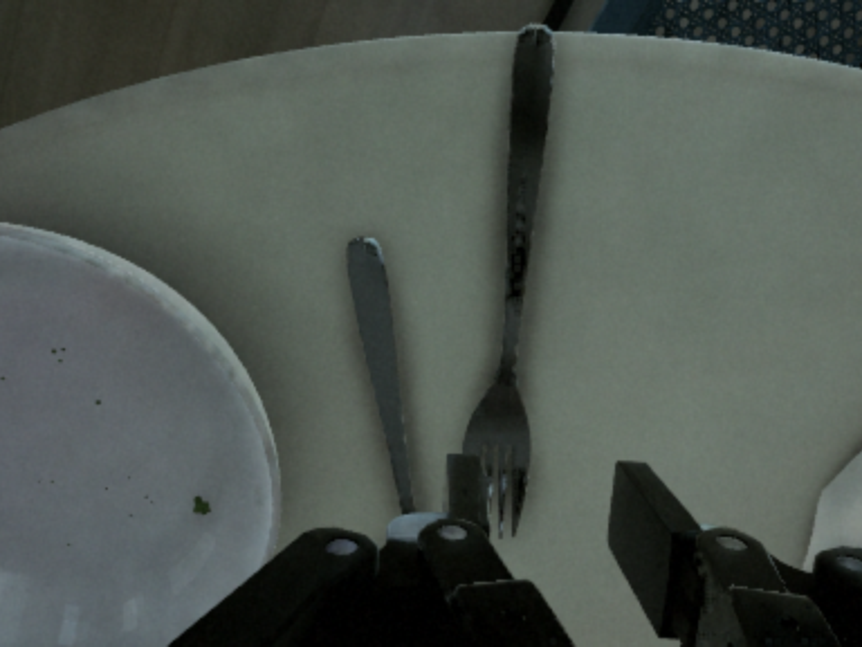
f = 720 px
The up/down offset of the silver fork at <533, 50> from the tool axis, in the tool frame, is 0.115 m up.
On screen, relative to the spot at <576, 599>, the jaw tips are higher.
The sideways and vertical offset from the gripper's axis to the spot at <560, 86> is 0.019 m to the right and 0.104 m up.
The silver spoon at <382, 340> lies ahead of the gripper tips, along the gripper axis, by 0.108 m.
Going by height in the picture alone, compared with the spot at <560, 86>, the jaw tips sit lower.
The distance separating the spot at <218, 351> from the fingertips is 0.109 m.
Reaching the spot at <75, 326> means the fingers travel 0.154 m to the left, 0.021 m up and 0.105 m forward.
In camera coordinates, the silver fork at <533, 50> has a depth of 0.236 m.
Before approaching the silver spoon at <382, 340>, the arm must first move 0.043 m to the left and 0.014 m up.
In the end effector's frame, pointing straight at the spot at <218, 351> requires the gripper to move up.
